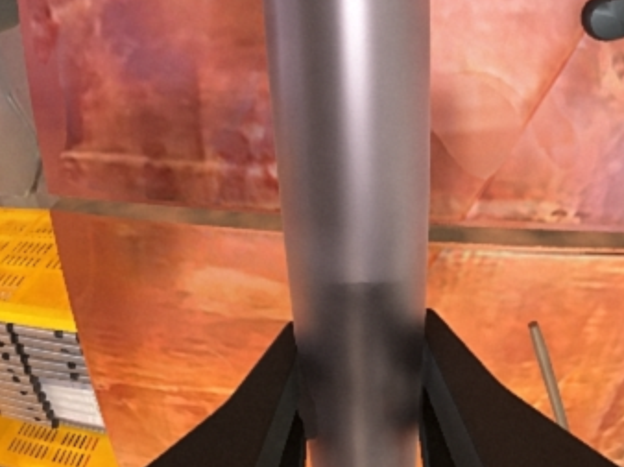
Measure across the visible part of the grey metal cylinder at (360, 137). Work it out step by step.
Real span ≈ 2.1 cm
Edge pixels: (275, 143), (429, 134)
Apparent span = √((429 − 275)² + (143 − 134)²) = 154 px
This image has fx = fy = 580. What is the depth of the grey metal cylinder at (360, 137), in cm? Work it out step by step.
Depth = focal length × real span ÷ apparent span = 580 × 2.1 ÷ 154 = 7.9 cm
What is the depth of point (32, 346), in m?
0.868
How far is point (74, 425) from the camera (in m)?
0.971
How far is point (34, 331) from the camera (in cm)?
84.3
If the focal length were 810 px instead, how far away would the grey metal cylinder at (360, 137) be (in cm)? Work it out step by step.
Depth = focal length × real span ÷ apparent span = 810 × 2.1 ÷ 154 = 11.0 cm
